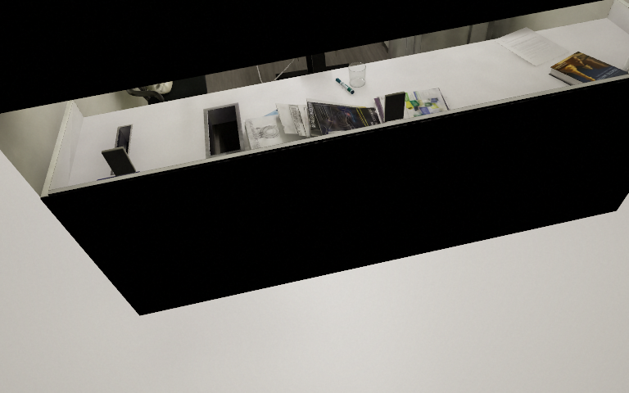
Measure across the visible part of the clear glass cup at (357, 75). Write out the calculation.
Actual span ≈ 11.9 cm
Opposite edges: (357, 62), (357, 87)
Apparent span = 87 − 62 = 25 px
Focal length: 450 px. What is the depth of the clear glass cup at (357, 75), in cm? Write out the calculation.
Distance from the camera = focal length × actual span / apparent span = 450 × 11.9 / 25 = 214.2 cm
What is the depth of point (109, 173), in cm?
185.0
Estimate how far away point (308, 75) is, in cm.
218.4
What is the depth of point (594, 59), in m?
1.998
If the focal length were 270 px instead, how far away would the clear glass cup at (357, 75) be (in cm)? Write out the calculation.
Distance from the camera = focal length × actual span / apparent span = 270 × 11.9 / 25 = 128.5 cm
